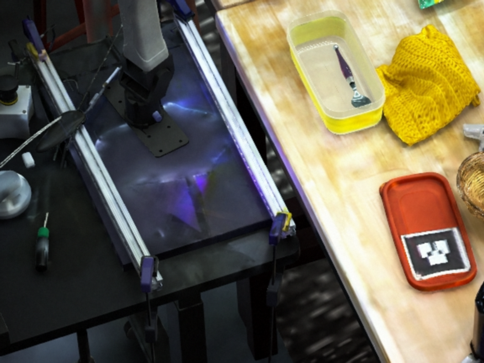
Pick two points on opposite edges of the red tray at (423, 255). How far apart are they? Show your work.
Real span ≈ 12.3 cm
Opposite edges: (394, 243), (462, 220)
Span in pixels = √((462 - 394)² + (243 - 220)²) = 72 px
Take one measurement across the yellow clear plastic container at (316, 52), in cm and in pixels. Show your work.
Real span ≈ 12.0 cm
Opposite edges: (305, 87), (367, 56)
Span in pixels = √((367 - 305)² + (87 - 56)²) = 69 px
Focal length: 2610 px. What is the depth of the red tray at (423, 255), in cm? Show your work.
Depth = focal length · real span / span in pixels = 2610 · 12.3 / 72 = 445.9 cm
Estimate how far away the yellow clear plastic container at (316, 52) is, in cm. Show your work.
Depth = focal length · real span / span in pixels = 2610 · 12.0 / 69 = 453.9 cm
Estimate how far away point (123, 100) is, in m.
4.602
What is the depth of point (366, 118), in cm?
440.3
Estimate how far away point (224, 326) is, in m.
5.388
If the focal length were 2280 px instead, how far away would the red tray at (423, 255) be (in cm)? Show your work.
Depth = focal length · real span / span in pixels = 2280 · 12.3 / 72 = 389.5 cm
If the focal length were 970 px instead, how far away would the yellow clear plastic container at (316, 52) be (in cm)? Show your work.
Depth = focal length · real span / span in pixels = 970 · 12.0 / 69 = 168.7 cm
